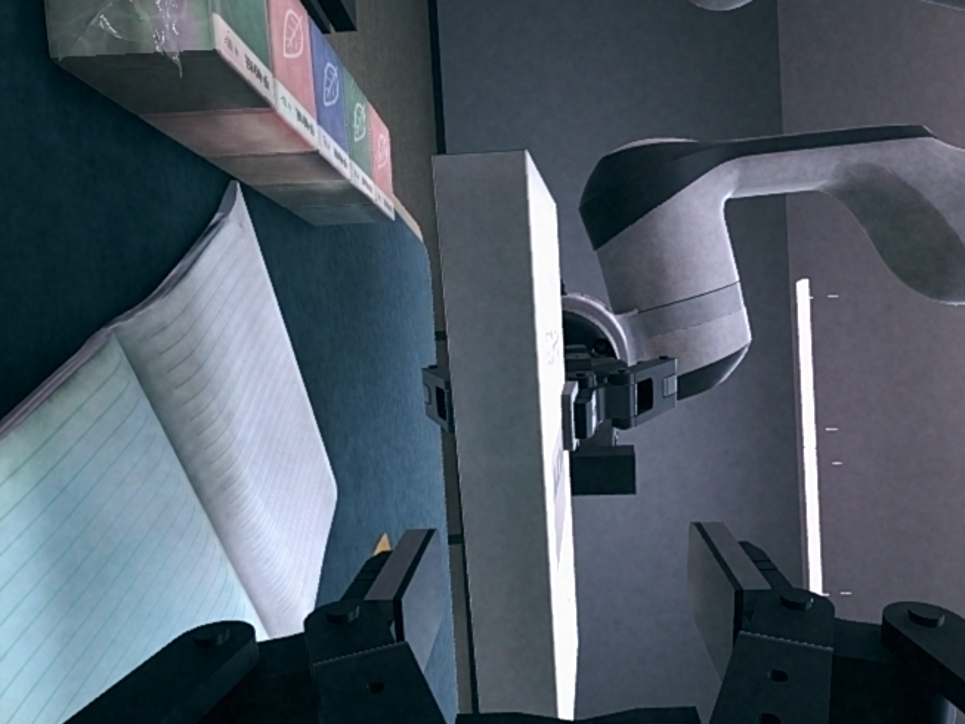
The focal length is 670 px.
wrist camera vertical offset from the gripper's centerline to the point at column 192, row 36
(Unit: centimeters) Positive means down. -14.9
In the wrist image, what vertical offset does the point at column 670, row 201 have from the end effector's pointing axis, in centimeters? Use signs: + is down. -11.5
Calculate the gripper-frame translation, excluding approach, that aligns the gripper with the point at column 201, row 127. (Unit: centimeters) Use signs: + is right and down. (-16.0, -13.1)
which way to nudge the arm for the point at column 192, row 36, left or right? left
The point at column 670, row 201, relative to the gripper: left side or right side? right
